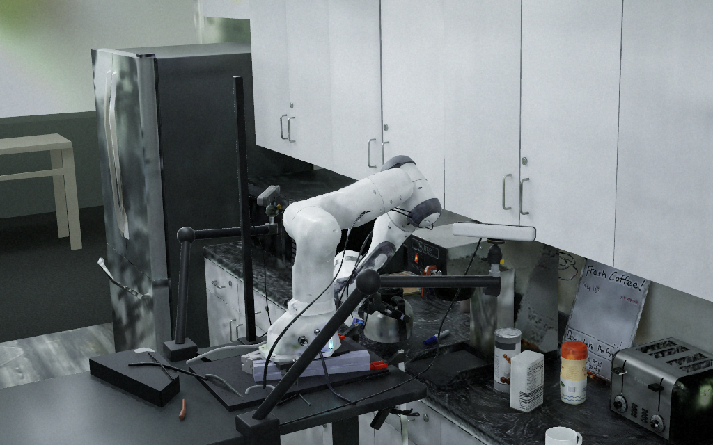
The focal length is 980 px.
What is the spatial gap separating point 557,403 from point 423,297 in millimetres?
498

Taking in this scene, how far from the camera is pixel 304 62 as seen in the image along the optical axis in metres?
4.042

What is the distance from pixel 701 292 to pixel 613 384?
512 millimetres

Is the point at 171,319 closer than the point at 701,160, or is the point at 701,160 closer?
the point at 701,160

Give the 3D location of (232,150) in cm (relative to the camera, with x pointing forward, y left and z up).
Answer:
(463.6, 58.3, 34.0)

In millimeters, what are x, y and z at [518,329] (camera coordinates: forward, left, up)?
(2931, -482, -320)

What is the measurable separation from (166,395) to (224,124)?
2.300m

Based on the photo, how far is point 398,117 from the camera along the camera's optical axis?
344.2 cm

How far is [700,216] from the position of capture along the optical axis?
229.3 centimetres

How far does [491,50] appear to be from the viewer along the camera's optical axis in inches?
114.61

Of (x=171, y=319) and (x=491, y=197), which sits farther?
(x=171, y=319)

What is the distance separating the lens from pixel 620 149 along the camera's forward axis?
249.7cm

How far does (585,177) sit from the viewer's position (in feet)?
8.628

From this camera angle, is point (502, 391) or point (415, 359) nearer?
point (502, 391)

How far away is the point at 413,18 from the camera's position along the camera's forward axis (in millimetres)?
3271

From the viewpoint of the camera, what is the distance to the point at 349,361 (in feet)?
8.531

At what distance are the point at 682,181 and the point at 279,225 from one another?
2061 mm
